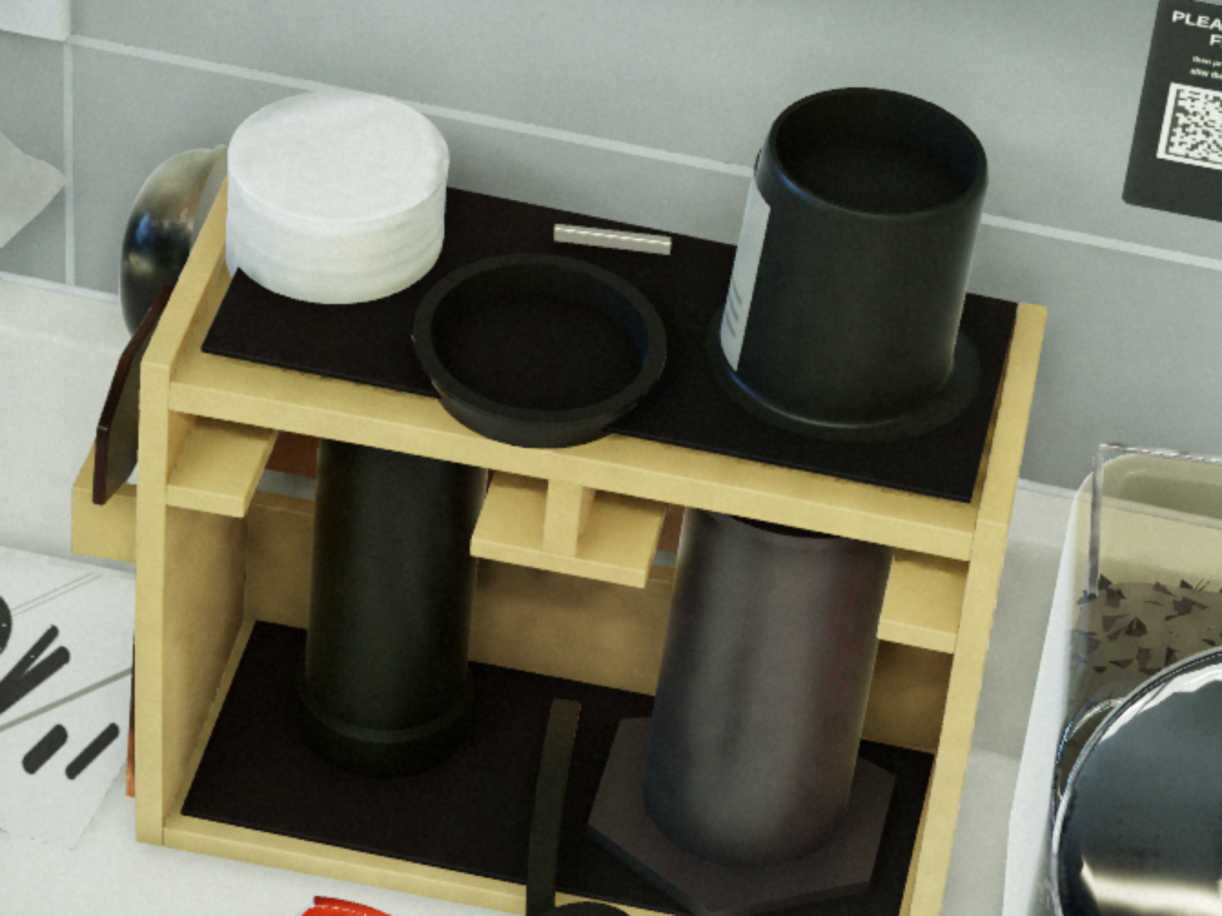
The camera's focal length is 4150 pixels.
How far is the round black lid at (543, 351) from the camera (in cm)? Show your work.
Physical span ≈ 7.4 cm
Endpoints: (415, 351), (666, 351)
Apparent span = 666 - 415 = 251 px
Depth = focal length × physical span / apparent span = 4150 × 7.4 / 251 = 122.4 cm
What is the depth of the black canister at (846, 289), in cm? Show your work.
Physical span ≈ 10.4 cm
Endpoints: (840, 440), (856, 87)
Apparent span = √((856 - 840)² + (440 - 87)²) = 353 px
Depth = focal length × physical span / apparent span = 4150 × 10.4 / 353 = 122.3 cm
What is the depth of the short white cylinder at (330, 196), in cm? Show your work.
Physical span ≈ 6.5 cm
Endpoints: (227, 194), (445, 200)
Apparent span = √((445 - 227)² + (200 - 194)²) = 218 px
Depth = focal length × physical span / apparent span = 4150 × 6.5 / 218 = 123.7 cm
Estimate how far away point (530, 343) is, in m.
1.23
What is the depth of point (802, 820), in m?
1.32
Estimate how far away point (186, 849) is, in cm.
133.0
